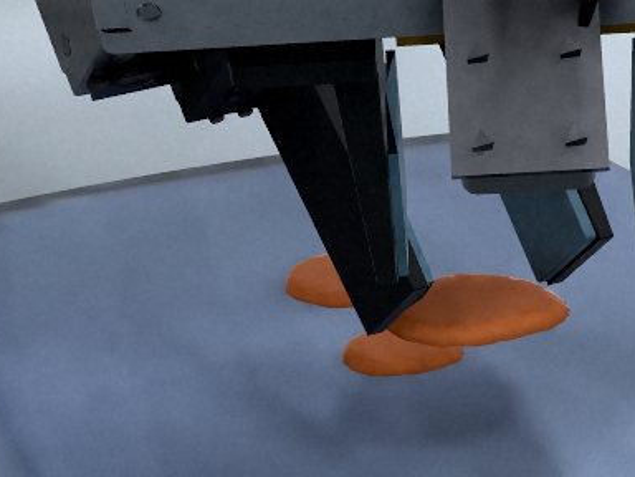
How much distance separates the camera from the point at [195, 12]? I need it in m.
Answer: 0.440
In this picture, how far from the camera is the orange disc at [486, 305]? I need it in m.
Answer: 0.599
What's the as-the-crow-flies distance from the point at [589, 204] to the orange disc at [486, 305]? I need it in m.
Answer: 0.035
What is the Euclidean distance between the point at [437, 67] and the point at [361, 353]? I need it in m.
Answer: 0.341
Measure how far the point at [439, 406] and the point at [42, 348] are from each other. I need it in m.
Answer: 0.126
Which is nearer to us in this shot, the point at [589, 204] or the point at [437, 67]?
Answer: point at [589, 204]
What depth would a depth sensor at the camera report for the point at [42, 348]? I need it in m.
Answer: 0.698
